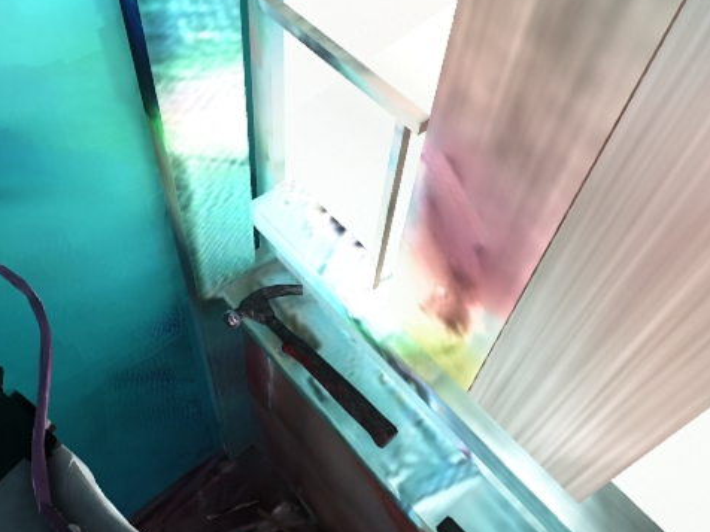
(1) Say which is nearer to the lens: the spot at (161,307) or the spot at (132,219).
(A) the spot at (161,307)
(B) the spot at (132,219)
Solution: B
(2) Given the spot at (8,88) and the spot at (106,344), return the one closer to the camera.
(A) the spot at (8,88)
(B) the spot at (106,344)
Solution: A
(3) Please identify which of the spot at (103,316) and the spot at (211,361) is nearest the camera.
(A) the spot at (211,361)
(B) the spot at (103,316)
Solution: B
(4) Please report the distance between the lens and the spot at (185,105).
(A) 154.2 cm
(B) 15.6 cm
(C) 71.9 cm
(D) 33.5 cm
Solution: C
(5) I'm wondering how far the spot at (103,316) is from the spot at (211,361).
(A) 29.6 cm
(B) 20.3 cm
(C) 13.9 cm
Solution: A
